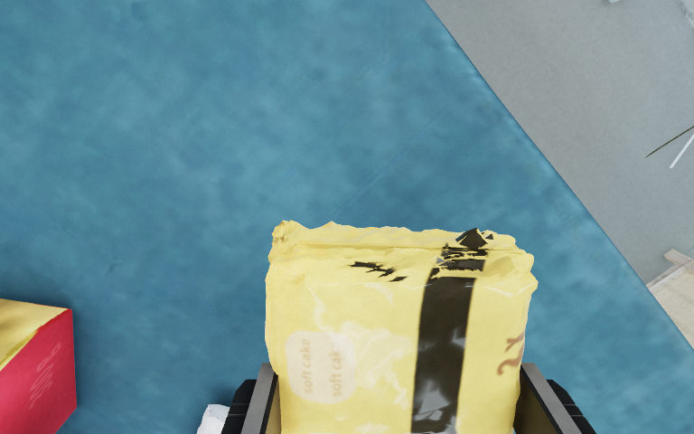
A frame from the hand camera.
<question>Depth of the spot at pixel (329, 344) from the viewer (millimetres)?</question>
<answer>About 113 millimetres.</answer>
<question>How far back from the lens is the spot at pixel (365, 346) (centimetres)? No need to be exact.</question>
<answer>About 11 centimetres.</answer>
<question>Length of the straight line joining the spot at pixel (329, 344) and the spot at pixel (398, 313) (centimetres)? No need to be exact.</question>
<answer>About 2 centimetres.</answer>
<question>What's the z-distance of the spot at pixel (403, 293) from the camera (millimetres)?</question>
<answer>About 107 millimetres.</answer>
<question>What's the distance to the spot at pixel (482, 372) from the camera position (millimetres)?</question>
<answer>About 115 millimetres.</answer>
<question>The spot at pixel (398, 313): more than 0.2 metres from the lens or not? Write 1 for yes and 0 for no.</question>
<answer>0</answer>
